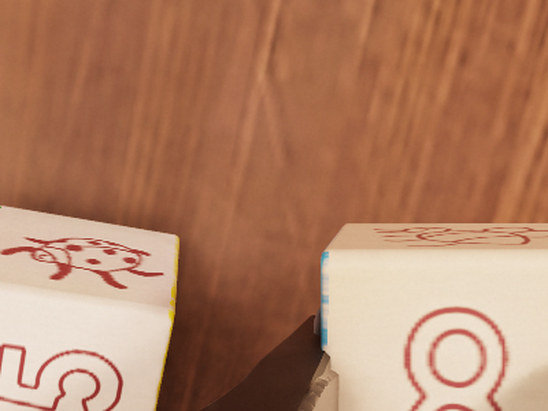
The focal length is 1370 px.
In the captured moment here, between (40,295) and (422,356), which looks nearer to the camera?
(422,356)

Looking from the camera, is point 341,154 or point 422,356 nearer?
point 422,356

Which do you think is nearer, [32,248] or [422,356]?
[422,356]

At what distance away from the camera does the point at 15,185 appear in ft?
0.772

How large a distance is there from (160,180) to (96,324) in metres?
0.034

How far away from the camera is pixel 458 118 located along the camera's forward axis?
0.233 m

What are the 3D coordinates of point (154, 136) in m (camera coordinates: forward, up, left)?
(0.233, 0.011, 0.020)

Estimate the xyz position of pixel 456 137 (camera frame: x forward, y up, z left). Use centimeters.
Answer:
(23.4, 1.2, -3.1)

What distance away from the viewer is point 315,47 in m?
0.227

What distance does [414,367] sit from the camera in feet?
0.471

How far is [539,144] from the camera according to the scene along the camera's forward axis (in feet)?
0.771

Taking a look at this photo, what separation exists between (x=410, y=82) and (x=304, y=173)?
2.4cm

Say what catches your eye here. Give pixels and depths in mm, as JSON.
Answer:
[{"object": "alphabet block", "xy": [428, 326], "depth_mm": 143}]

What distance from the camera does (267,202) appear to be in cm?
23.8

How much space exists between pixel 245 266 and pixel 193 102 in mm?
31

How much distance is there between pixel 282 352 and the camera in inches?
5.68

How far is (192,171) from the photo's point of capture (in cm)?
23.5

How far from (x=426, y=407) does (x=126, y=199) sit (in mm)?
104
